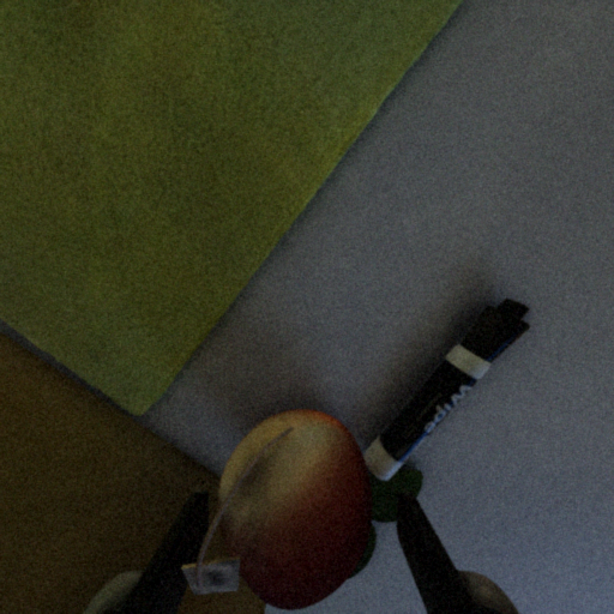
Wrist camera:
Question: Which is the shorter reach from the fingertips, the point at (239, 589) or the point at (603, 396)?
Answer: point at (239, 589)

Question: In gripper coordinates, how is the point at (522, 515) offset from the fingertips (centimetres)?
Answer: right: 15.4, down: 5.7 and forward: 3.9

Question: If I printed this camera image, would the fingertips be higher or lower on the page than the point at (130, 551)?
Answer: Higher

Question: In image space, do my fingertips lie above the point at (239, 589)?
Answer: Yes

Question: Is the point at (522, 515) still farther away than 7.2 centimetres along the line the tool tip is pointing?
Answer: No

